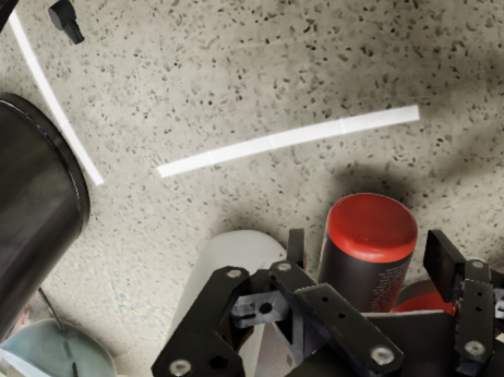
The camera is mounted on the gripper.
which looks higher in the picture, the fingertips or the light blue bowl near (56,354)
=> the fingertips
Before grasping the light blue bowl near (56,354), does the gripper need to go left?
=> yes
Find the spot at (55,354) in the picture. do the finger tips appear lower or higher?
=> higher
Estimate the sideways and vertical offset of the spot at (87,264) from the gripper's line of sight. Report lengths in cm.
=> 24.8 to the left, 7.2 down
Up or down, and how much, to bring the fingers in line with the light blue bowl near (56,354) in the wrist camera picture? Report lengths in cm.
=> 21.6 down
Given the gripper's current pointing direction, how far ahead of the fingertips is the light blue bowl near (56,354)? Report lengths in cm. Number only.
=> 6.9
